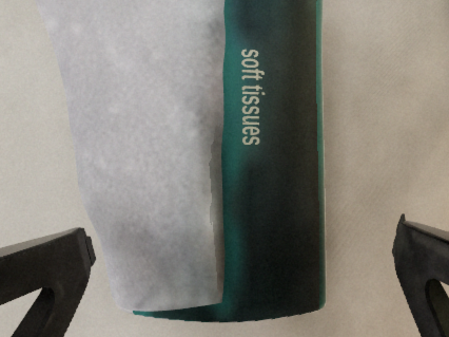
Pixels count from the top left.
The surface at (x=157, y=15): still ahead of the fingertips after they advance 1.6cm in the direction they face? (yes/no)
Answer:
Yes
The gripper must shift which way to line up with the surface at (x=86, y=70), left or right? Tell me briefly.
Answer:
From what I can see, left.
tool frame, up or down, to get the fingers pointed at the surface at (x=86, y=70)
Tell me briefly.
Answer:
Move the gripper up.
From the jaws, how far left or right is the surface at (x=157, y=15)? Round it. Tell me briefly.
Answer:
Just about 3cm to the left.
